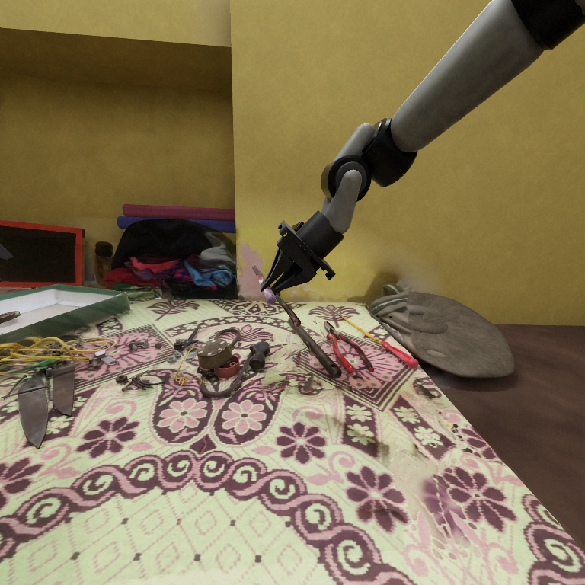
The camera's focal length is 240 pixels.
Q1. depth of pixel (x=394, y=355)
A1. 47.1 cm

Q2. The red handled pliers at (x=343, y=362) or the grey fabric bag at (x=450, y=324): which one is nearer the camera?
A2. the red handled pliers

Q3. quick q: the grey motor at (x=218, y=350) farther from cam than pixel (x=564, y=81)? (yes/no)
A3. no

